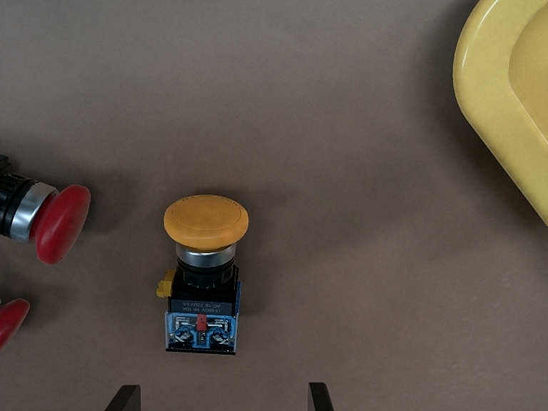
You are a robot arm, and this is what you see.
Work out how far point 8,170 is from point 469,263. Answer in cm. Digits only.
23.9
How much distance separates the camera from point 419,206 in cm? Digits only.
22.2
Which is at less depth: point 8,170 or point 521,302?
point 8,170
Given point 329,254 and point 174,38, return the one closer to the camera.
point 174,38
